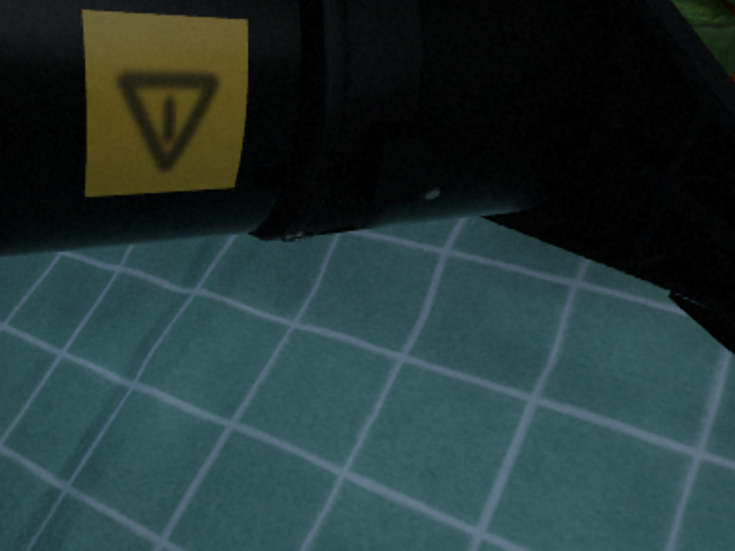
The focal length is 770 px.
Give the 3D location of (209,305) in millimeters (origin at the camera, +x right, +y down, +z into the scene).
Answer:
(-57, 10, 293)

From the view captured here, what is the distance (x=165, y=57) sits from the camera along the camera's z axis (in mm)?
84

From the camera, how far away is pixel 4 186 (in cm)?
8.6

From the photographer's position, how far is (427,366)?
9.54 inches

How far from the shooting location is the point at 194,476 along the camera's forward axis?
259 millimetres

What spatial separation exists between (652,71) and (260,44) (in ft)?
0.198

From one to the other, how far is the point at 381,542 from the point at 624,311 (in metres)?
0.094

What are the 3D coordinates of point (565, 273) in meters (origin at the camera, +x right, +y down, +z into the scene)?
(0.062, -0.001, 0.233)

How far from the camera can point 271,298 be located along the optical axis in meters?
0.288

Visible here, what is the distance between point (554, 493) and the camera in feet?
0.667

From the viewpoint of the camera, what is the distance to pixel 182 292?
1.011ft

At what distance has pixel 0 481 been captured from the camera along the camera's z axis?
0.294 metres

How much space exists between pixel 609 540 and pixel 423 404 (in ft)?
0.223

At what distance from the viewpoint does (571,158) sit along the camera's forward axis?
12.1 centimetres

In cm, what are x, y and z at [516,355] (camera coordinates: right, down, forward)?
(4.6, 2.4, 23.0)
